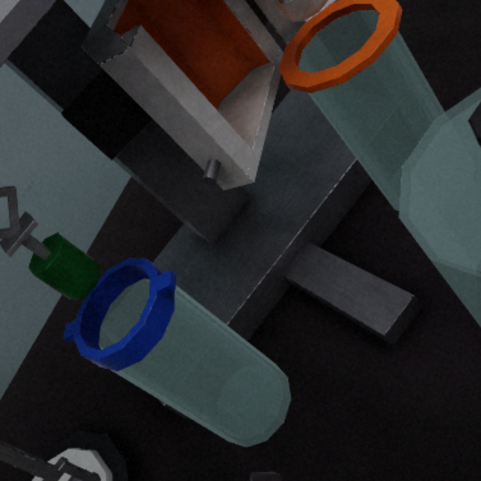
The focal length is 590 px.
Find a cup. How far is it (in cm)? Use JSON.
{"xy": [109, 334], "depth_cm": 27.4}
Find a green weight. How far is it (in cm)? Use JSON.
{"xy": [56, 251], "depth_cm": 22.3}
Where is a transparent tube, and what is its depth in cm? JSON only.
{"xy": [373, 95], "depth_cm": 25.6}
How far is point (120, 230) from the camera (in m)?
0.501
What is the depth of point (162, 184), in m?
0.344
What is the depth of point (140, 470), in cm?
33.5
